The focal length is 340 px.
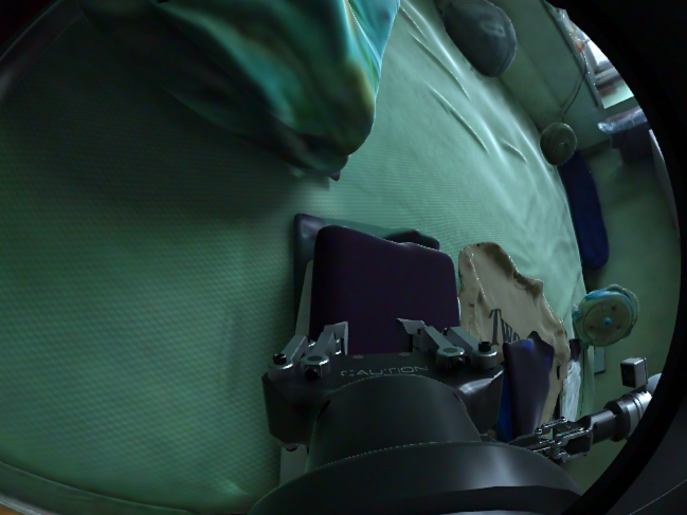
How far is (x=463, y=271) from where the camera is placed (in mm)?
541

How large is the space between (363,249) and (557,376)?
785 mm

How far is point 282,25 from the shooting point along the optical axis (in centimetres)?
19.7

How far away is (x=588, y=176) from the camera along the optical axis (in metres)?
1.50

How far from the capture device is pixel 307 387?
11.0 cm

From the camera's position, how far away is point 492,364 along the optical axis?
11.2cm

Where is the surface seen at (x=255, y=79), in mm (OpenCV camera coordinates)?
(-65, -129, 215)

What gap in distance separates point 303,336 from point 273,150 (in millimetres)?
212

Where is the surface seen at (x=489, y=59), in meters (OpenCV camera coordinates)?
(0.535, -0.722, 0.997)

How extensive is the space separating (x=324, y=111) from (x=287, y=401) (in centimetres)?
23.4

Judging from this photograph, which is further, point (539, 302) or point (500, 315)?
point (539, 302)

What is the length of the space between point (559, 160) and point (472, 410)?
5.702 feet

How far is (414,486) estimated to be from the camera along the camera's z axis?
3.4 centimetres

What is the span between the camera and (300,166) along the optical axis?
0.34m

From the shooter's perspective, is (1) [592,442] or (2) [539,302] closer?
(1) [592,442]

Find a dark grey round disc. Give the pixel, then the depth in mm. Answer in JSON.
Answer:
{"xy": [557, 150], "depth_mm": 1348}

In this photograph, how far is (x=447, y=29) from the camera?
94.7 centimetres

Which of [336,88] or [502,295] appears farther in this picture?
[502,295]
